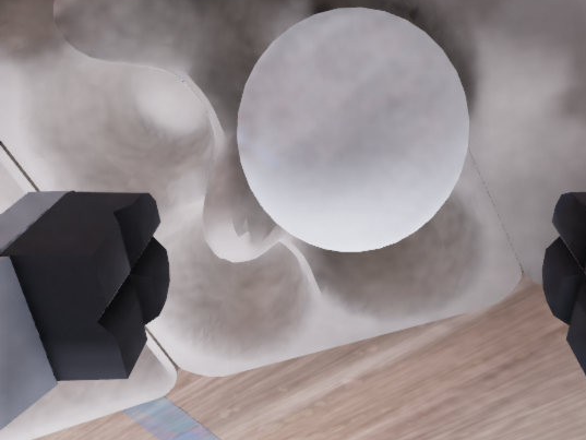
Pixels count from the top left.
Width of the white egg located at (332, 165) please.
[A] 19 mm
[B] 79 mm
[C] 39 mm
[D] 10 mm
C
